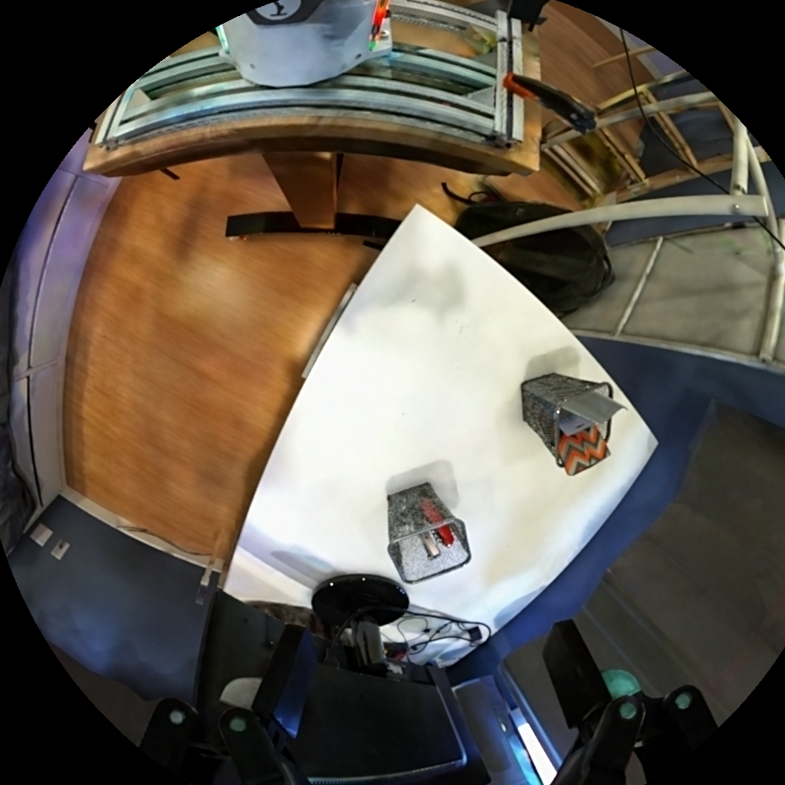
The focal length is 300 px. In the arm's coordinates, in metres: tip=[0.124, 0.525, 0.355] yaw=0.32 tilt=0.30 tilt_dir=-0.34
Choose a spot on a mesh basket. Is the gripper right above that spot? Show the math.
Mesh basket: at (552, 375)
Where the gripper would land: (362, 391)
Error right in the image ≈ 0.266 m
Error up in the image ≈ 0.010 m
Image right, in the arm's axes = (cos(yaw), sin(yaw)) = (cos(0.32), sin(0.32)) = (0.949, 0.315)
Image up, in the arm's axes = (-sin(yaw), cos(yaw)) = (-0.315, 0.949)
Move = error right · image right + error up · image up = 0.266 · (0.949, 0.315) + 0.010 · (-0.315, 0.949) = (0.249, 0.093) m
Target = tip + move = (0.124, 0.525) + (0.249, 0.093) = (0.373, 0.618) m
Distance to move = √(0.249² + 0.093²) = 0.266 m
Lined up (within 0.02 m)? 0.266 ≥ 0.02, so no
